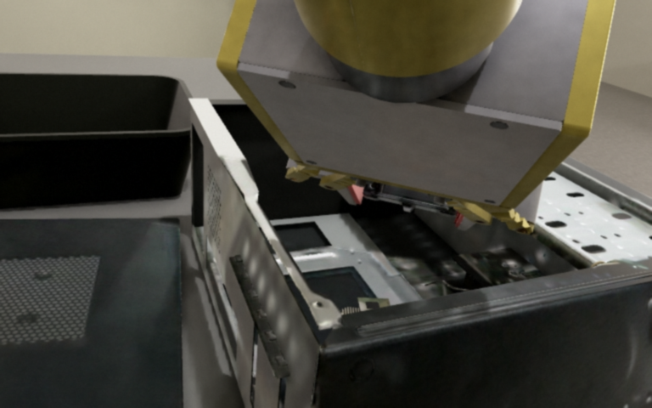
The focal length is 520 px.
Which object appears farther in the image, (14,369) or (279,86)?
(14,369)

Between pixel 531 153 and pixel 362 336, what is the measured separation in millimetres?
144

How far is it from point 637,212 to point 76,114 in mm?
805

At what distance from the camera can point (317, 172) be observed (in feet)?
0.82

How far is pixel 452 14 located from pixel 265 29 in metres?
0.06

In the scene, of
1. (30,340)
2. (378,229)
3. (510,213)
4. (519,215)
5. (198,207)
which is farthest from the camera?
(378,229)

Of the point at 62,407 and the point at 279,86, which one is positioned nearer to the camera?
the point at 279,86

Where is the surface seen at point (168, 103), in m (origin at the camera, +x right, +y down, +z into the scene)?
(-0.270, -0.173, 0.892)

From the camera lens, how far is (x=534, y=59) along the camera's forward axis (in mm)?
120

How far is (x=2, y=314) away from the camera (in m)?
0.47

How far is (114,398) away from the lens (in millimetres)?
405

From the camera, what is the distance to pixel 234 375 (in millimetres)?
450

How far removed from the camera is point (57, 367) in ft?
1.39

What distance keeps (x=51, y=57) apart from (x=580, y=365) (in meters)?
1.45

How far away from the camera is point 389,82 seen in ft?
0.37

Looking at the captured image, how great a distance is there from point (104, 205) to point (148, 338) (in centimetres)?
28.9

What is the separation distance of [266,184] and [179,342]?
0.24 m

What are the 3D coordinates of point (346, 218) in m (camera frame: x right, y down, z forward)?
(0.028, 0.020, 0.703)

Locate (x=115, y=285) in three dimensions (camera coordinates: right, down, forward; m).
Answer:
(-0.214, 0.083, 0.530)

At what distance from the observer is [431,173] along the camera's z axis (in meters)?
0.18

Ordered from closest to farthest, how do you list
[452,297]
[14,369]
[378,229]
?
[452,297] → [14,369] → [378,229]

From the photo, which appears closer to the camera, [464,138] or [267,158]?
[464,138]

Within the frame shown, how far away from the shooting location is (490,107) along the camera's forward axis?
0.392 ft
